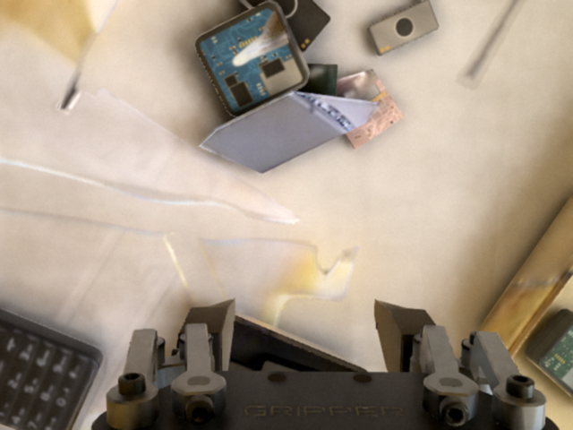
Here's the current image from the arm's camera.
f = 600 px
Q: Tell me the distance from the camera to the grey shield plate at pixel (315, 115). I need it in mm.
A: The grey shield plate at pixel (315, 115) sits about 271 mm away.
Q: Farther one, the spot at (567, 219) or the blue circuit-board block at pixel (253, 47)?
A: The spot at (567, 219), it's more distant.
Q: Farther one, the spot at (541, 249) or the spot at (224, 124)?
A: The spot at (541, 249) is the more distant one.
